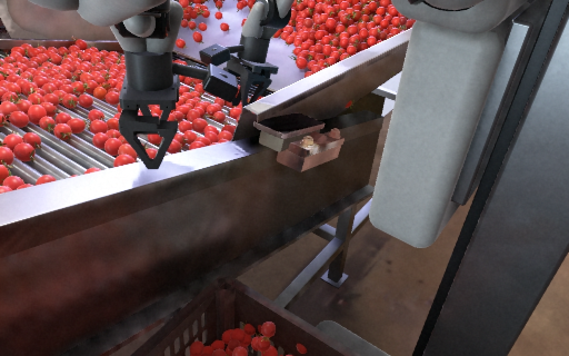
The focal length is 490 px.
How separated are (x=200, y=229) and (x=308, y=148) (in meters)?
0.235

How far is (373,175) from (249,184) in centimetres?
138.0

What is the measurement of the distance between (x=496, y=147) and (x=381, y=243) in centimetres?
131.0

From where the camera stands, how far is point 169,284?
2.556ft

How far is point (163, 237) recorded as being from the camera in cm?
71.7

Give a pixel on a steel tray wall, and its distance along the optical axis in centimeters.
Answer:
(358,68), 95.1 centimeters

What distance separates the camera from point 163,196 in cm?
67.3

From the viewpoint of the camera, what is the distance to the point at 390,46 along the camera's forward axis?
1028 millimetres

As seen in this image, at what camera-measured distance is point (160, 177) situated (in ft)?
2.174

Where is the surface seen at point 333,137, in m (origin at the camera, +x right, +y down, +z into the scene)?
(0.097, -0.080, 0.951)

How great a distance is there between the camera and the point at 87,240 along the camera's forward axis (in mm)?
590

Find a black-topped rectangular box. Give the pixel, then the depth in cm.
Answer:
[286, 127], 85.3 cm

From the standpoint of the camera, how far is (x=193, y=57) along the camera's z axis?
140.9 cm

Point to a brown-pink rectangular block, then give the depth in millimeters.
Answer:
[319, 146], 887 millimeters

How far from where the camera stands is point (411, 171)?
0.566 metres

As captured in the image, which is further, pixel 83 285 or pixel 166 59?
pixel 83 285

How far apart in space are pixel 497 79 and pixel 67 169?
0.578 meters

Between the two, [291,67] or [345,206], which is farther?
[291,67]

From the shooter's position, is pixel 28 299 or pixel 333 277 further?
pixel 333 277

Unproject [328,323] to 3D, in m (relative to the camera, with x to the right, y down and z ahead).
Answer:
(0.115, 0.381, 1.274)
